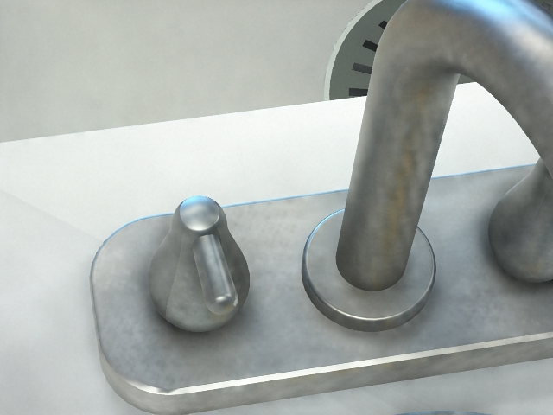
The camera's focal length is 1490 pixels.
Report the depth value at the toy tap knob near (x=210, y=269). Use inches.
14.6

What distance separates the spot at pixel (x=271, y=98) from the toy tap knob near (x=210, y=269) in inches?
25.5

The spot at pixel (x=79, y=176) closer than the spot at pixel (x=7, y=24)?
Yes

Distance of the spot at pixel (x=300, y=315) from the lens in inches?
16.4

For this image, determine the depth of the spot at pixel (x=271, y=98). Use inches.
39.9

